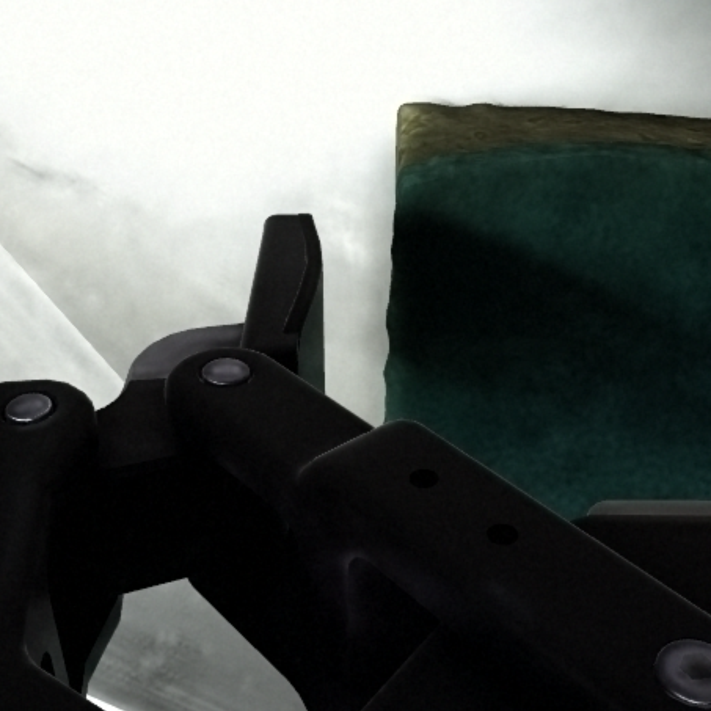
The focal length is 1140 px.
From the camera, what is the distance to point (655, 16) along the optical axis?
0.566 ft

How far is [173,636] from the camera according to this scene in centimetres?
22.4

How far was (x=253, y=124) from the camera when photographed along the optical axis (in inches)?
7.30

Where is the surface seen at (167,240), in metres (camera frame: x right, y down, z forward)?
(-0.032, -0.020, 0.195)

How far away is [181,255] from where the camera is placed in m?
0.196

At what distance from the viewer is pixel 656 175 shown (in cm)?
16.4

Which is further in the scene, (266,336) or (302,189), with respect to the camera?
(302,189)

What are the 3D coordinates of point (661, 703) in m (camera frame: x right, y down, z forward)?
(0.020, 0.022, 0.073)

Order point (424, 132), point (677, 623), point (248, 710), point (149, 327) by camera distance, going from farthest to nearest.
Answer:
point (248, 710) → point (149, 327) → point (424, 132) → point (677, 623)

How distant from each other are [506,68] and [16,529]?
0.375 feet

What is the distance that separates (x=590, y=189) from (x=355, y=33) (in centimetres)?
4.5

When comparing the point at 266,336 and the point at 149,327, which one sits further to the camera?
the point at 149,327

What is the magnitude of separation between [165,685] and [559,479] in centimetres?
9.4

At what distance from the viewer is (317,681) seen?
10.9cm

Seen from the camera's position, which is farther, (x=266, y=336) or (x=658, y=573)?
(x=266, y=336)

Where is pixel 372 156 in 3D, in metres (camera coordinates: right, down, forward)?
(0.003, -0.033, 0.186)

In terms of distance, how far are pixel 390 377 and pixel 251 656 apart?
0.252 feet

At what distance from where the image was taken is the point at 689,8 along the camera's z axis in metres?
0.172

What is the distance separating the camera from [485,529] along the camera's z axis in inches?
3.46

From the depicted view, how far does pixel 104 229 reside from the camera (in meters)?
0.195

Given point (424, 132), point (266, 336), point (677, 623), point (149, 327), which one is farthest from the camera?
point (149, 327)

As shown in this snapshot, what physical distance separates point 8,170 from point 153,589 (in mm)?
83

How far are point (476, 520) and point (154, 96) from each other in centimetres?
11.8
